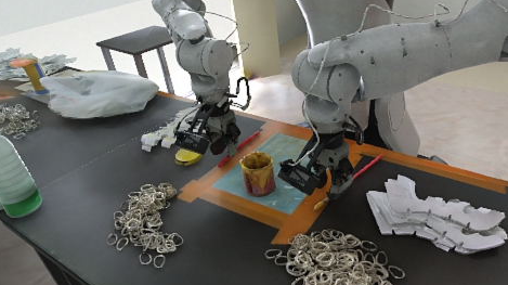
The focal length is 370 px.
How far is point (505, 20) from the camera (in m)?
0.518
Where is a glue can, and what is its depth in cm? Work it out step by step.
Location: (252, 164)
Edges: (254, 151), (264, 197)
Size in the image = √((264 - 254)² + (197 - 151)²) = 47 px
Physical size ≈ 9.9 cm
Depth = focal length · physical size / size in the image = 370 · 9.9 / 47 = 77.9 cm
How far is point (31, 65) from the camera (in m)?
1.299
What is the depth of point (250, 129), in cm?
104.0
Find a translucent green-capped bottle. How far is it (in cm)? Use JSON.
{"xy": [12, 197], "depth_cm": 75.0}
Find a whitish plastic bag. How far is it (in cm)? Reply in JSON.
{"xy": [98, 87], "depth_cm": 120.6}
